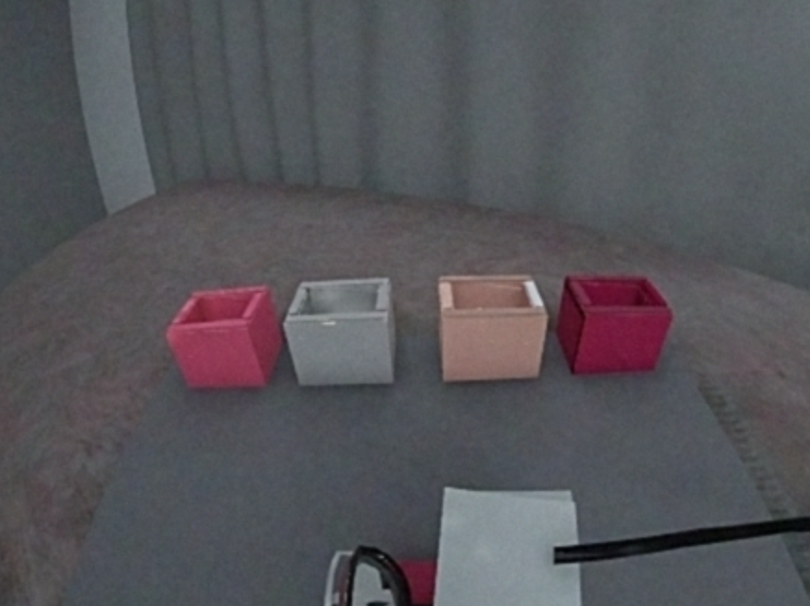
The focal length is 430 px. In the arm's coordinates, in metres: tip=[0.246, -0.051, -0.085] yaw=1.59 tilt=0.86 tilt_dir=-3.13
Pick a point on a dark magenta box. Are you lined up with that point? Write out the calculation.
Dark magenta box: pixel (584, 330)
Where the gripper would land if lowered straight down: (428, 567)
Error right in the image ≈ 0.091 m
Error up in the image ≈ 0.129 m
Image right, in the arm's axes = (cos(yaw), sin(yaw)) = (cos(1.59), sin(1.59)) = (-0.019, 1.000)
Image up, in the arm's axes = (-sin(yaw), cos(yaw)) = (-1.000, -0.019)
Move = error right × image right + error up × image up = 0.091 × (-0.019, 1.000) + 0.129 × (-1.000, -0.019) = (-0.131, 0.089) m
New position = tip + move = (0.246, -0.051) + (-0.131, 0.089) = (0.115, 0.038) m
Length of the move = √((-0.131)² + 0.089²) = 0.158 m
Lined up (within 0.02 m)? 0.158 ≥ 0.02, so no
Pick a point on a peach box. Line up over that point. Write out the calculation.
Peach box: pixel (484, 328)
Where the gripper would land if lowered straight down: (428, 567)
Error right in the image ≈ 0.029 m
Error up in the image ≈ 0.126 m
Image right, in the arm's axes = (cos(yaw), sin(yaw)) = (cos(1.59), sin(1.59)) = (-0.019, 1.000)
Image up, in the arm's axes = (-sin(yaw), cos(yaw)) = (-1.000, -0.019)
Move = error right × image right + error up × image up = 0.029 × (-0.019, 1.000) + 0.126 × (-1.000, -0.019) = (-0.127, 0.027) m
New position = tip + move = (0.246, -0.051) + (-0.127, 0.027) = (0.119, -0.024) m
Length of the move = √((-0.127)² + 0.027²) = 0.130 m
Lined up already (within 0.02 m)? 0.130 ≥ 0.02, so no
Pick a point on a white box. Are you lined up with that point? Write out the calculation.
White box: pixel (338, 330)
Where the gripper would land if lowered straight down: (428, 567)
Error right in the image ≈ -0.055 m
Error up in the image ≈ 0.122 m
Image right, in the arm's axes = (cos(yaw), sin(yaw)) = (cos(1.59), sin(1.59)) = (-0.019, 1.000)
Image up, in the arm's axes = (-sin(yaw), cos(yaw)) = (-1.000, -0.019)
Move = error right × image right + error up × image up = -0.055 × (-0.019, 1.000) + 0.122 × (-1.000, -0.019) = (-0.121, -0.057) m
New position = tip + move = (0.246, -0.051) + (-0.121, -0.057) = (0.125, -0.108) m
Length of the move = √((-0.121)² + (-0.057)²) = 0.134 m
Lined up (within 0.02 m)? 0.134 ≥ 0.02, so no
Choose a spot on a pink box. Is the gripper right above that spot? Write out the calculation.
Pink box: pixel (221, 327)
Where the gripper would land if lowered straight down: (428, 567)
Error right in the image ≈ -0.130 m
Error up in the image ≈ 0.119 m
Image right, in the arm's axes = (cos(yaw), sin(yaw)) = (cos(1.59), sin(1.59)) = (-0.019, 1.000)
Image up, in the arm's axes = (-sin(yaw), cos(yaw)) = (-1.000, -0.019)
Move = error right × image right + error up × image up = -0.130 × (-0.019, 1.000) + 0.119 × (-1.000, -0.019) = (-0.117, -0.132) m
New position = tip + move = (0.246, -0.051) + (-0.117, -0.132) = (0.129, -0.183) m
Length of the move = √((-0.117)² + (-0.132)²) = 0.176 m
Lined up (within 0.02 m)? 0.176 ≥ 0.02, so no
